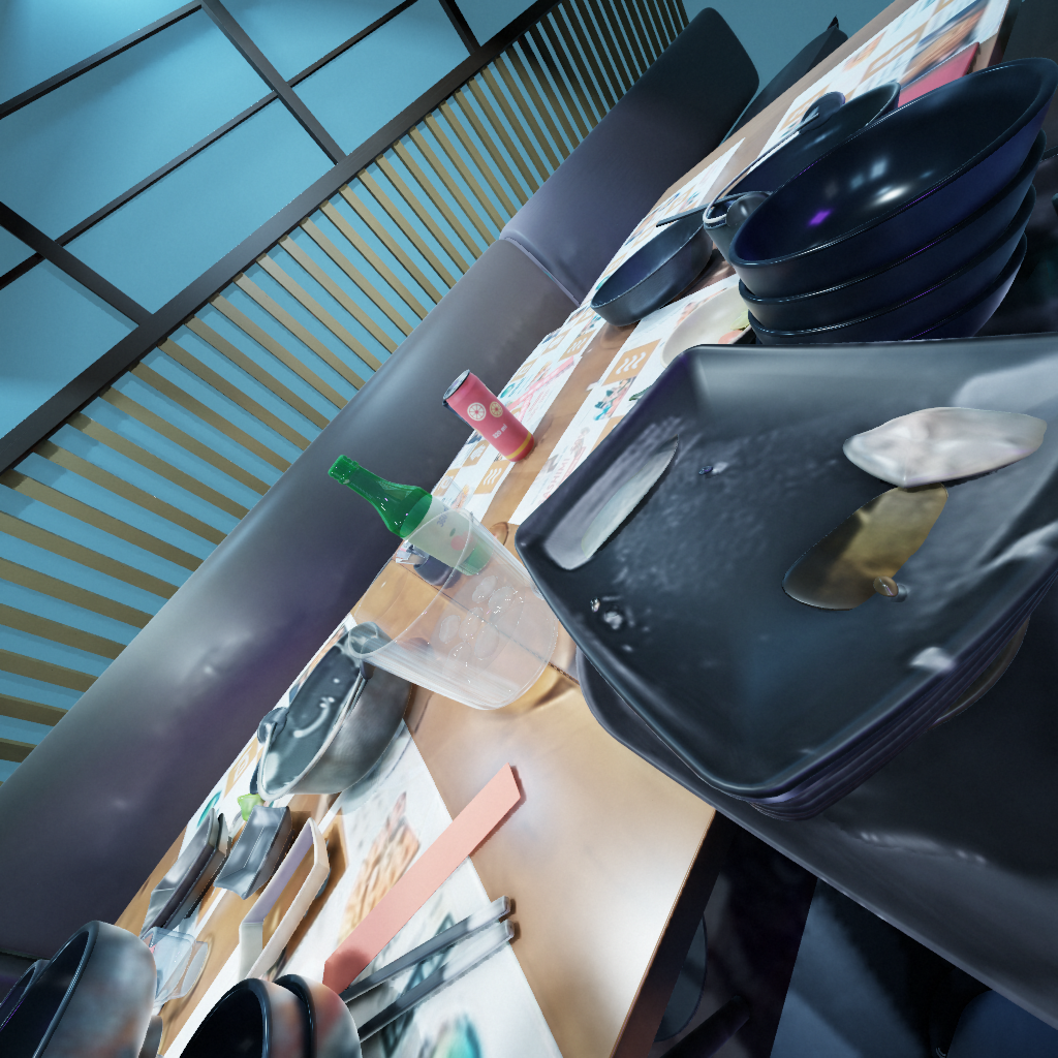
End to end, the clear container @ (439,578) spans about 170 millimeters.
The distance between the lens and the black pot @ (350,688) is 466 millimeters.
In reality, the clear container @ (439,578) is 117 millimeters wide.
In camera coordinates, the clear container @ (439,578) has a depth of 355 millimeters.
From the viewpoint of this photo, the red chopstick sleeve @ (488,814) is 240 millimeters away.
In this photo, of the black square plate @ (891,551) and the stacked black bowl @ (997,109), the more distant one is the stacked black bowl.
